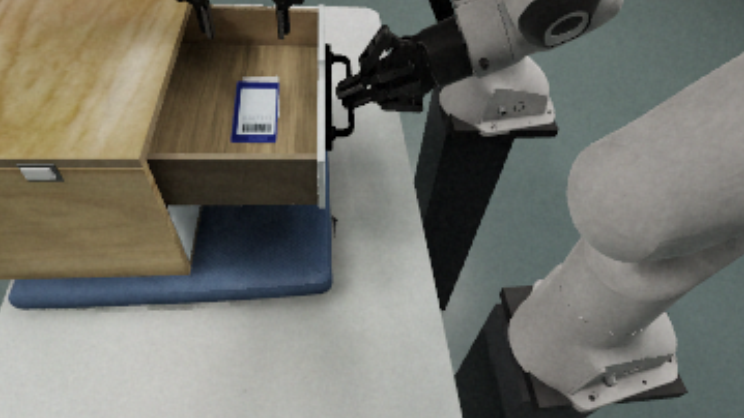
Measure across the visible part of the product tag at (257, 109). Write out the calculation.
Actual size ≈ 5.7 cm
Edges: (234, 109), (279, 109)
Size in the image = 279 - 234 = 45 px
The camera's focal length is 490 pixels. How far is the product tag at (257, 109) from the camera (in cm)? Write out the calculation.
Distance from the camera = focal length · actual size / size in the image = 490 · 5.7 / 45 = 62.1 cm
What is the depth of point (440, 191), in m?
1.049
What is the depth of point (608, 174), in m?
0.342
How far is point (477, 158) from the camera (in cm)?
98.1
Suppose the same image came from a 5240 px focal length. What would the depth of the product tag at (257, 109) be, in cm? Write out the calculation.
Distance from the camera = focal length · actual size / size in the image = 5240 · 5.7 / 45 = 663.7 cm
